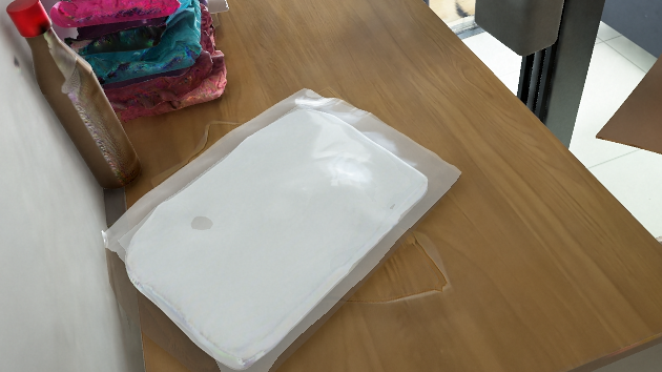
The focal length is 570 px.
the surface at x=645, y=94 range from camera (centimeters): 63
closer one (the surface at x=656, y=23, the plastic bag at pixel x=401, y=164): plastic bag at pixel x=401, y=164
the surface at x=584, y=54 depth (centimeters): 123
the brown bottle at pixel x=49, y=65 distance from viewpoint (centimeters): 55
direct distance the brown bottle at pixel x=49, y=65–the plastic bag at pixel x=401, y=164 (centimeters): 37
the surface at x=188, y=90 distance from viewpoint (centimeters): 76
